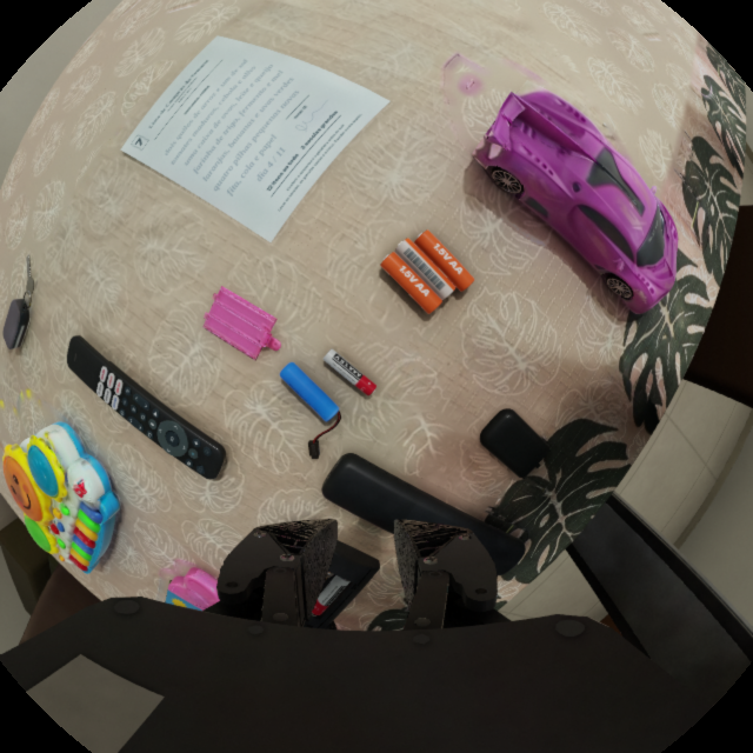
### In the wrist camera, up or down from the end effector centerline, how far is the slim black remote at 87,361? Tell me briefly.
Around 0.102 metres up, I think.

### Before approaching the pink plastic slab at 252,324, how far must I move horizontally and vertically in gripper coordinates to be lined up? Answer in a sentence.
The in-plane displacement from the gripper axis to the pink plastic slab at 252,324 amounts to 0.088 metres to the left and 0.128 metres up.

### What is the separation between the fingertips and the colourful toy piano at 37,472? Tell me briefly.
0.366 metres in a straight line.

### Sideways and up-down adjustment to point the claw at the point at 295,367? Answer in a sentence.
Move 0.053 metres to the left and 0.095 metres up to align with the point at 295,367.

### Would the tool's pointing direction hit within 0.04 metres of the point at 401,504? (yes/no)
yes

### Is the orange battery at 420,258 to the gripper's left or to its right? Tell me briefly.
Should be right.

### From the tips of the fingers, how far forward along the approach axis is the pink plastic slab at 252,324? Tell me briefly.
0.056 metres in the pointing direction.

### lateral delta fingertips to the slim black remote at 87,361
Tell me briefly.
About 0.272 metres to the left.

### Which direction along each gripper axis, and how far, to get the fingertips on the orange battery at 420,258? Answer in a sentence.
The TCP reaches the orange battery at 420,258 after a tool-frame translation of 0.036 metres to the right, 0.166 metres up and 0.030 metres forward.

